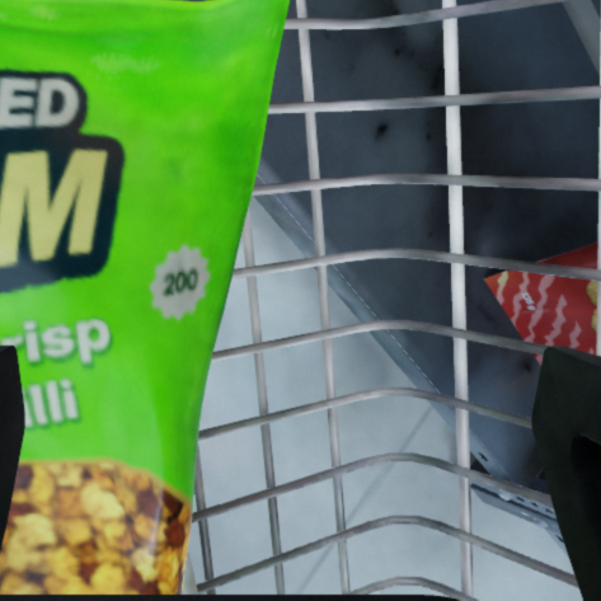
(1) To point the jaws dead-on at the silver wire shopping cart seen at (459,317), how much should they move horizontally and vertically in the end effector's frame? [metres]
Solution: 0.060 metres right; 0.050 metres down
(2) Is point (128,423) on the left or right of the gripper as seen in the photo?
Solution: left
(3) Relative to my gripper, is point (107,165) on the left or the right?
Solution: left
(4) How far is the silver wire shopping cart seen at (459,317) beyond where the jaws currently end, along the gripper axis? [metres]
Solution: 0.113 metres
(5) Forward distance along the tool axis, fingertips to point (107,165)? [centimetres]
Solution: 7.4 centimetres
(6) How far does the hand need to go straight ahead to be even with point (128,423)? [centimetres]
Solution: 4.6 centimetres
